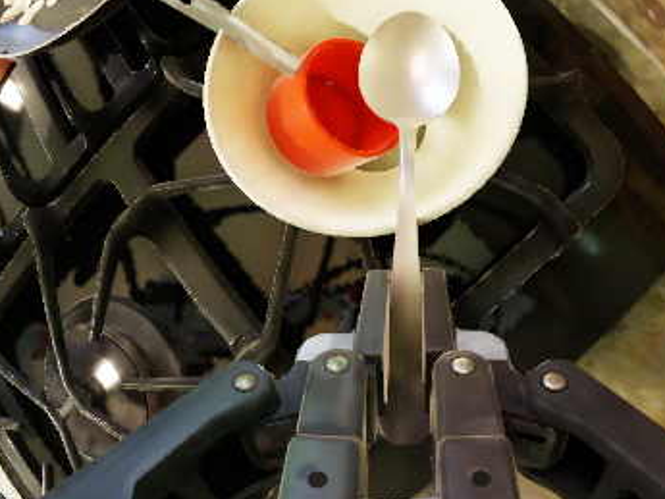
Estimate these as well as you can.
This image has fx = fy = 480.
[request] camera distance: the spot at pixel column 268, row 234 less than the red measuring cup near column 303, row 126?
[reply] nope
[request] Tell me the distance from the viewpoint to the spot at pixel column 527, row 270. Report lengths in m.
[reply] About 0.232 meters from the camera.
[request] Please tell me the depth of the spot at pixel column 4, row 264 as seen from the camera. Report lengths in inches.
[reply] 11.7 inches or so.
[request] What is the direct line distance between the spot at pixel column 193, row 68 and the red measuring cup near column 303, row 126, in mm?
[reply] Just about 132 millimeters.
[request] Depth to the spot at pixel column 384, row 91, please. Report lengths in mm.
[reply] 179 millimeters, roughly.
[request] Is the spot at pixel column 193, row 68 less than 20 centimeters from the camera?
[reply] nope
